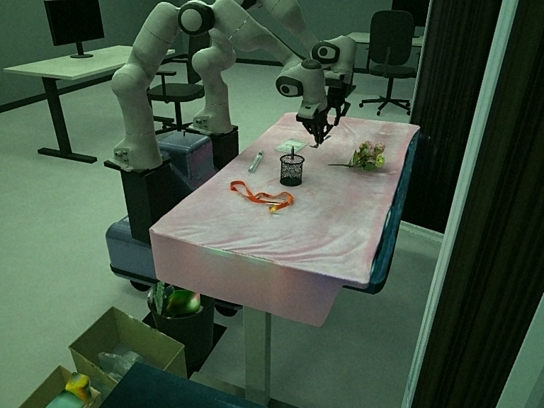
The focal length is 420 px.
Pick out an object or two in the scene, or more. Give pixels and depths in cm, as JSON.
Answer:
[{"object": "artificial flower bouquet", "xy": [367, 161], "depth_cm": 166.2}, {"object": "black mesh holder", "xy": [287, 180], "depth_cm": 154.4}, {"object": "orange lanyard", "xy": [286, 204], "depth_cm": 138.6}]

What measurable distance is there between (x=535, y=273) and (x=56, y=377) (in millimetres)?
1568

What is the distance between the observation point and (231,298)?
4.155 feet

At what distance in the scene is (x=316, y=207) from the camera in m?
1.418

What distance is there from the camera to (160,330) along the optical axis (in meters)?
1.630

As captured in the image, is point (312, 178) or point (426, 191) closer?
point (312, 178)

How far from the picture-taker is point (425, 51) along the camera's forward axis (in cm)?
210.8

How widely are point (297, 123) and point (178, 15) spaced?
98.6 cm

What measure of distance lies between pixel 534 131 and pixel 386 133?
68.06 inches

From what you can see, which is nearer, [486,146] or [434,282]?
[486,146]

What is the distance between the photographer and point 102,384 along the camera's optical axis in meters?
1.425

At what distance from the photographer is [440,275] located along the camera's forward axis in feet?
2.638

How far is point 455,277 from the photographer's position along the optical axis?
691 mm

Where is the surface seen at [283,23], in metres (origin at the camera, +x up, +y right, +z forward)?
(0.724, 0.047, 1.674)

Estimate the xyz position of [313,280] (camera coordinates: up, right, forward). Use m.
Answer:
(-0.204, 0.111, 1.119)

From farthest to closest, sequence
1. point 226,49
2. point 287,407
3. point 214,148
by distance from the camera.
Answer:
point 214,148
point 226,49
point 287,407

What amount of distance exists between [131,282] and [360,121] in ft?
4.824

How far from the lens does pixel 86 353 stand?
61.63 inches
